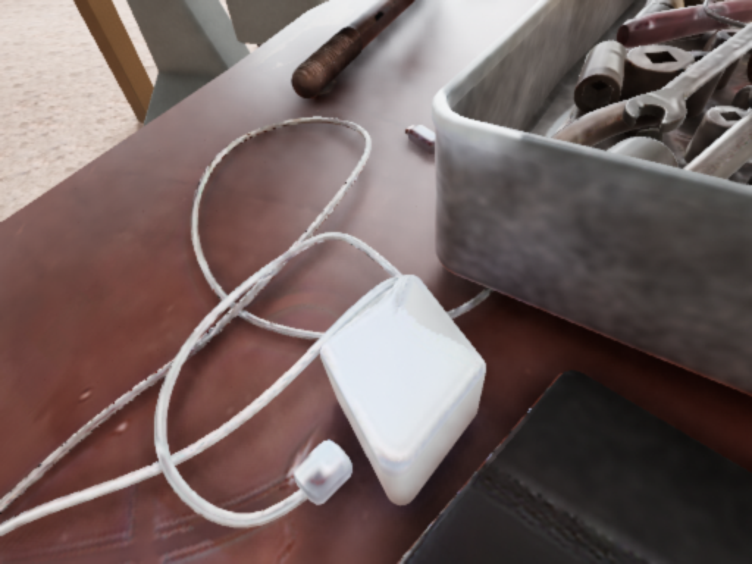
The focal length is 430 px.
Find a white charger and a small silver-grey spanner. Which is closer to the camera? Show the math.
White charger: pixel (388, 373), depth ≈ 10.3 cm
Small silver-grey spanner: pixel (652, 103), depth ≈ 15.5 cm
Compare the depths: 10.3 < 15.5
Answer: white charger
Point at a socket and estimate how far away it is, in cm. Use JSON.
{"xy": [601, 68], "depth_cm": 17.3}
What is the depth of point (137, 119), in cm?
167.4
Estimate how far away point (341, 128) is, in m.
0.226
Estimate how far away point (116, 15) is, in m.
1.399
